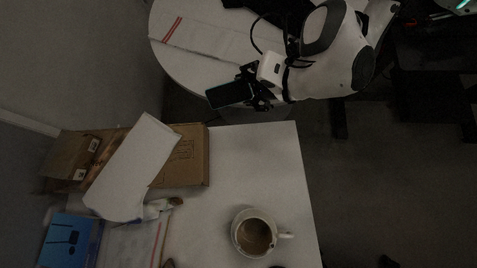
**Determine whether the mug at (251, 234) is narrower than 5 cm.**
no

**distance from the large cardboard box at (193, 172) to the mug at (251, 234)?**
23.4 cm

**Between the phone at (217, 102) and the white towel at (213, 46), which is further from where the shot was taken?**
the white towel

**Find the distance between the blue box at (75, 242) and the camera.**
51.3 cm

